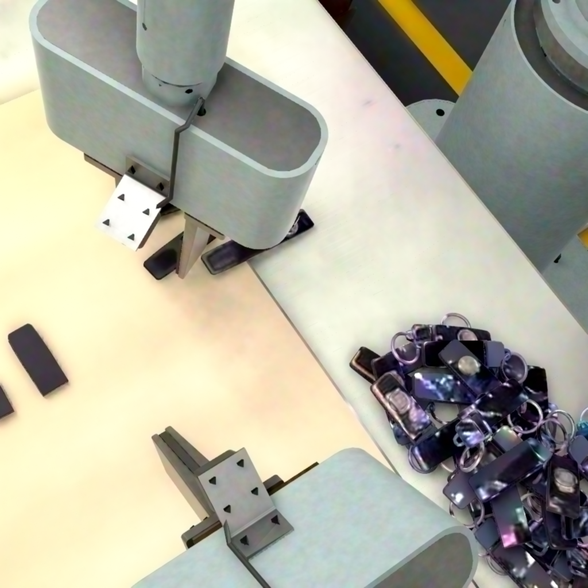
(1) need distance the dark strap clip at (456, 363) to the black strap clip at (417, 338)
Use cm. Tell me briefly.
Solution: I get 3.3 centimeters.
(2) Can you tell how far the black strap clip at (417, 338) is from the camera? Use cm. Tell me briefly.
Solution: 64.1 centimeters from the camera.
(3) Give the depth of the dark strap clip at (456, 363) relative to the camera. Use cm. Tell me briefly.
Solution: Estimated at 62.6 centimeters.
(4) In this photo, does point (103, 166) lie less than 40 centimeters from the point the shot was taken from?
Solution: no
(5) Distance of point (366, 410) from the lens? Use cm. Tell me briefly.
Solution: About 63.9 centimeters.
(6) From the camera's point of view, is point (267, 145) or point (73, 188) farther away? Tell me briefly.
Solution: It's point (73, 188).
(7) How far into the scene is point (521, 303), counting from the camera? Use cm. Tell me briefly.
Solution: The camera is 69.5 centimeters from point (521, 303).
